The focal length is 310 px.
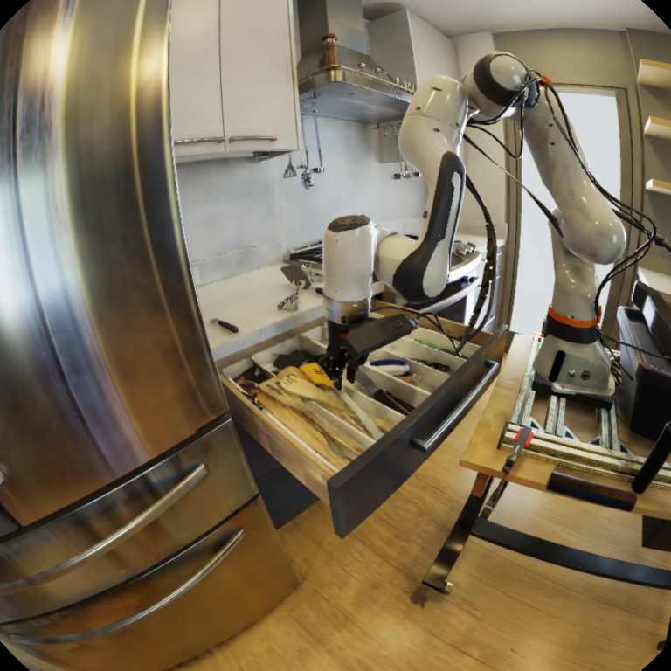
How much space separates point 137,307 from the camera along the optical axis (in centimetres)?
35.9

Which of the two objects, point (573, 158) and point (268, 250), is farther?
point (268, 250)

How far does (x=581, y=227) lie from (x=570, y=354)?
10.51 inches

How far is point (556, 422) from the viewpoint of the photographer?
1.669 feet

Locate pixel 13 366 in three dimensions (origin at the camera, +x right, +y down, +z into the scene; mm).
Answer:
(-391, 38, 234)

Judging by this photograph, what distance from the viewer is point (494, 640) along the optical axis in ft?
1.911

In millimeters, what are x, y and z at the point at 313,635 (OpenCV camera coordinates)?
(-75, 1007, 704)

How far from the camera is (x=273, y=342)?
0.933 m

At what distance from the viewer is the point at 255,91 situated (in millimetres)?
837

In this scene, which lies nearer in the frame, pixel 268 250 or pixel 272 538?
pixel 272 538

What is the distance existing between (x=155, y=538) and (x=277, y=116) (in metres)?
1.284

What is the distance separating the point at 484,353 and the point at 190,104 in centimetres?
110.8

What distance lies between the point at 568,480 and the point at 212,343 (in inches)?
31.00

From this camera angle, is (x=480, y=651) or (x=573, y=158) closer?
(x=573, y=158)

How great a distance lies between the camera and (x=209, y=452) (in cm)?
50.6

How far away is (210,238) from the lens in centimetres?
123.2

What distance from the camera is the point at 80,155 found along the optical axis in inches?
9.47
